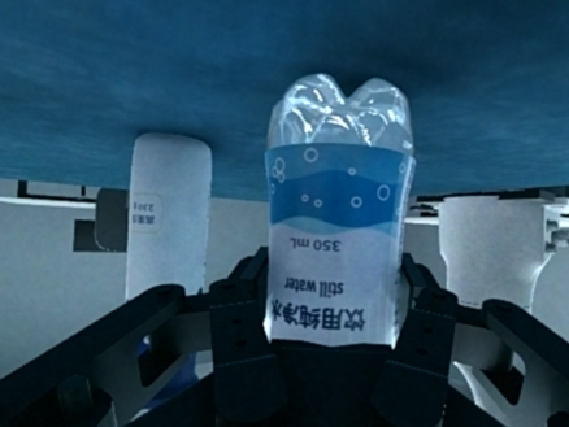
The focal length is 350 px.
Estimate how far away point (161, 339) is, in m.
0.105
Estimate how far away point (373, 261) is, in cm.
12.2
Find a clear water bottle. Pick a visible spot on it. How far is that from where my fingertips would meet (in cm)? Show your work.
Where the fingertips would meet: at (333, 273), depth ≈ 15.5 cm
Clear water bottle: at (337, 261), depth ≈ 11.9 cm
Ahead = object depth − fingertip depth = 11.9 − 15.5 = -3.6 cm
Right of the fingertips ≈ 0.1 cm
Down from the fingertips ≈ -0.9 cm
Distance = √(ahead² + right² + down²) = √((-3.6)² + 0.1² + (-0.9)²) = 3.7 cm
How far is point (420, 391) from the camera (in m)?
0.061
